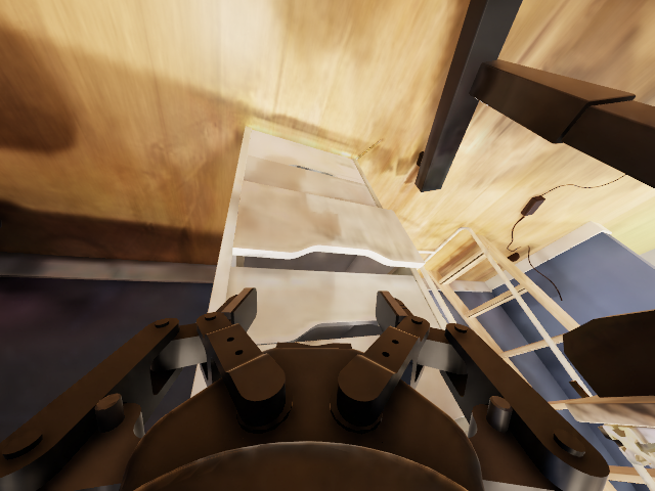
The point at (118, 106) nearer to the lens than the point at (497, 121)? Yes.
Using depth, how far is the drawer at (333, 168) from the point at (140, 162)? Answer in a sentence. They're about 57.9cm apart.
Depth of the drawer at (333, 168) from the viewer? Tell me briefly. About 59.6cm.
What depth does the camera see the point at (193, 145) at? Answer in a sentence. The camera is 60.1cm from the point at (193, 145).
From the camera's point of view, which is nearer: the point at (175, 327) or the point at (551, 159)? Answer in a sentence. It's the point at (175, 327).
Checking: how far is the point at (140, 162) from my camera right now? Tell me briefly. Somewhere near 61.1cm.
